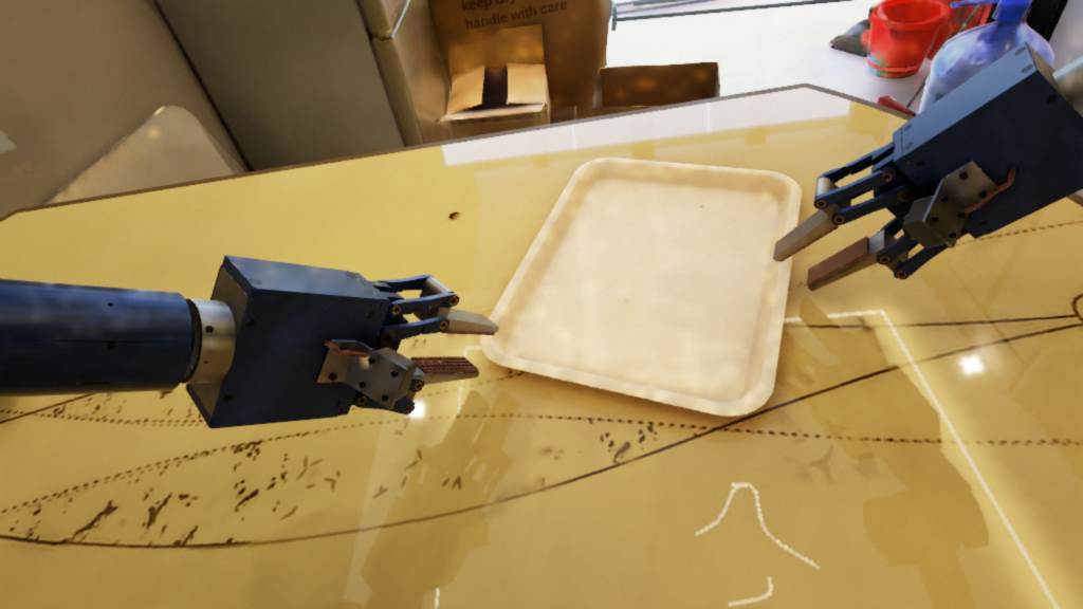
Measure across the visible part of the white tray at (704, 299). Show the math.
Physical size ≈ 22.9 cm
Edge pixels: (521, 261), (786, 299)
Apparent size = √((786 − 521)² + (299 − 261)²) = 268 px
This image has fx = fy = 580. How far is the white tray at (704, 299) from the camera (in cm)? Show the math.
Distance from the camera = focal length × physical size ÷ apparent size = 580 × 22.9 ÷ 268 = 49.6 cm
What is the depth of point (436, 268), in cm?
58.1
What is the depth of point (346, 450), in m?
0.442
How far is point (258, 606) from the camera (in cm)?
36.8
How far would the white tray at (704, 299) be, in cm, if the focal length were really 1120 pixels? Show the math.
Distance from the camera = focal length × physical size ÷ apparent size = 1120 × 22.9 ÷ 268 = 95.7 cm
